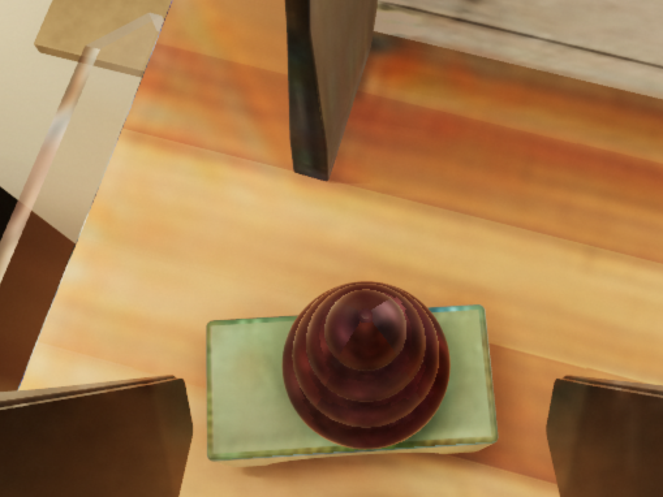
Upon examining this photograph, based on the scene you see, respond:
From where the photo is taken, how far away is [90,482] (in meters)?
0.086

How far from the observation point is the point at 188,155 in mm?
224

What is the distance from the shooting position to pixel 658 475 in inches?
3.15

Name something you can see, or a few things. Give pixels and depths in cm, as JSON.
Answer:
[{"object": "dark red ridged cone", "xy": [356, 364], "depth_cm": 13.3}]

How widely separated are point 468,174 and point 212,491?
0.103m

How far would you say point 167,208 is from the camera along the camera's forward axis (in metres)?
0.220

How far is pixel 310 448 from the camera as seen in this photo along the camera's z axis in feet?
0.563

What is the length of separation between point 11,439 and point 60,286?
15.2cm

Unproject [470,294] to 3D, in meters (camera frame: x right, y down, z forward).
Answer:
(0.035, 0.012, 0.209)

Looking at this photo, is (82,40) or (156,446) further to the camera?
(82,40)

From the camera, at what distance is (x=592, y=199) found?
216mm

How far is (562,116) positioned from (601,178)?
0.067ft

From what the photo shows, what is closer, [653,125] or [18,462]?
[18,462]

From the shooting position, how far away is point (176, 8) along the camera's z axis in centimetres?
23.8

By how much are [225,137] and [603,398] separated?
0.150 meters

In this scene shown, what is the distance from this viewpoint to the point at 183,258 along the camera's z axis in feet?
0.707

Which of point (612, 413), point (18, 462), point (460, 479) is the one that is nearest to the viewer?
point (18, 462)

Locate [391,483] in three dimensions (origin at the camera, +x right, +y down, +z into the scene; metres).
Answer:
(0.014, 0.056, 0.197)
